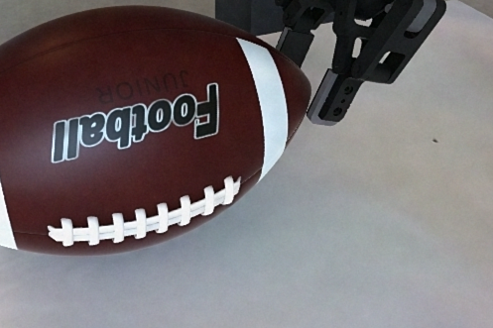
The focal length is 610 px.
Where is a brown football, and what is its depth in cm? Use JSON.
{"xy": [61, 156], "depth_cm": 30.5}
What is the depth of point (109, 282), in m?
0.37
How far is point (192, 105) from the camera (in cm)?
32.0
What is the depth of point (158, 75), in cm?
31.8
